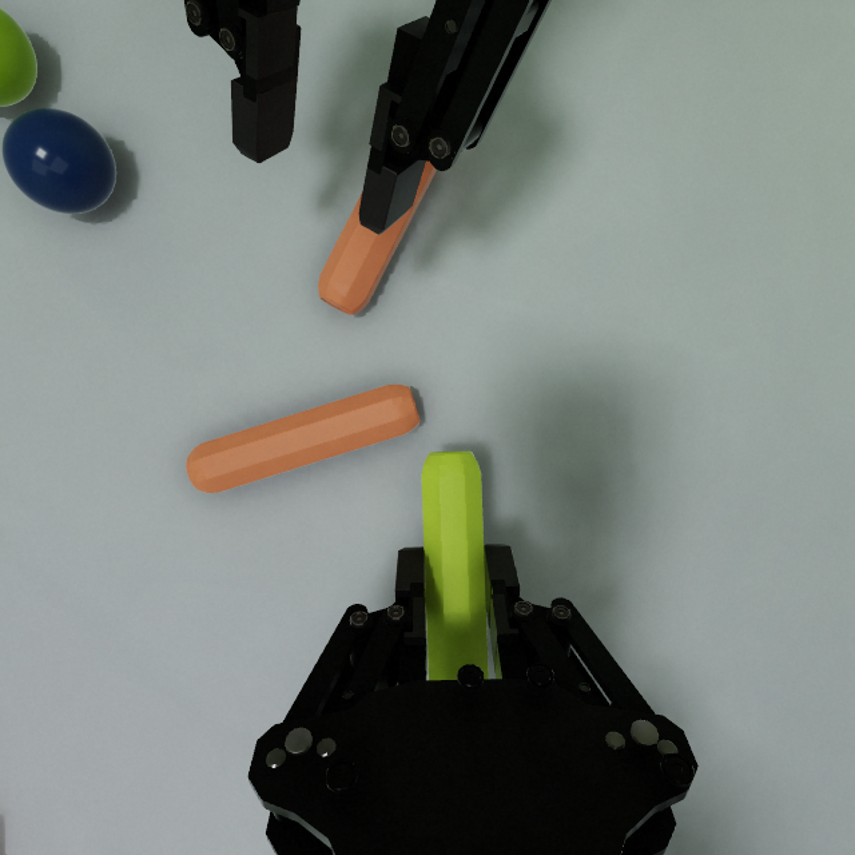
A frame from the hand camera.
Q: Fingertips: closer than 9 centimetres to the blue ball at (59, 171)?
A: Nope.
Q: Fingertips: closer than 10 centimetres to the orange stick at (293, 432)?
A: Yep.
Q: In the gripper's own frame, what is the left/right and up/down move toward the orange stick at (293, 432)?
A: Left: 5.5 centimetres, up: 2.9 centimetres.
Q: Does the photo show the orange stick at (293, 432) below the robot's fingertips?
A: Nope.
